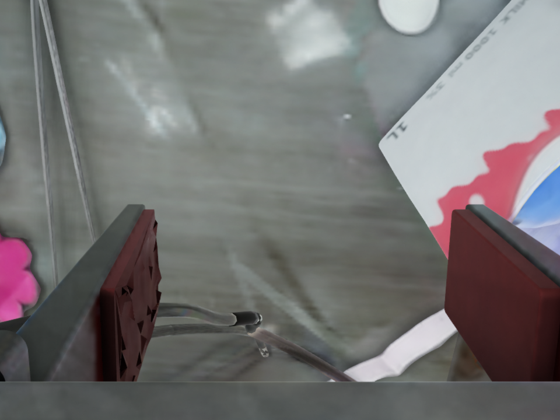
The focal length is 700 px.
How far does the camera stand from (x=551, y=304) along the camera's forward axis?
9.6cm

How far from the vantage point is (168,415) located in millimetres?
43

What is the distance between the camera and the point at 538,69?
7.83 inches

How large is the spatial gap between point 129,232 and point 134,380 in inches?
1.01

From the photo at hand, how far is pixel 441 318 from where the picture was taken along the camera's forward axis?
0.295m

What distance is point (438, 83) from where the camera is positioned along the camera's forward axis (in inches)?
9.66

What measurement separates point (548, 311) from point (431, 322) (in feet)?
0.669

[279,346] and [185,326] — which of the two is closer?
[185,326]

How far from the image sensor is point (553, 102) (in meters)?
0.182

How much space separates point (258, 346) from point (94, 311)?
216 mm

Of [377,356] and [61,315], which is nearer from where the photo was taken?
[61,315]

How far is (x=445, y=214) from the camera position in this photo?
0.197 m

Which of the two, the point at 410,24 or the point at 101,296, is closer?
the point at 101,296

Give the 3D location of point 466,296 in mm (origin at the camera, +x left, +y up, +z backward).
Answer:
(-33, -15, -127)

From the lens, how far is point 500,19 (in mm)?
238

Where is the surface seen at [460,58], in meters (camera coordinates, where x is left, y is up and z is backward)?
(-0.062, 0.052, -0.243)

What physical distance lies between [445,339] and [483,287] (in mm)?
190

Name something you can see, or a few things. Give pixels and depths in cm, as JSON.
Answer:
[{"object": "long thin tweezers", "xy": [38, 69], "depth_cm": 24.1}, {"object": "white strip", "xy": [410, 347], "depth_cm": 30.0}]
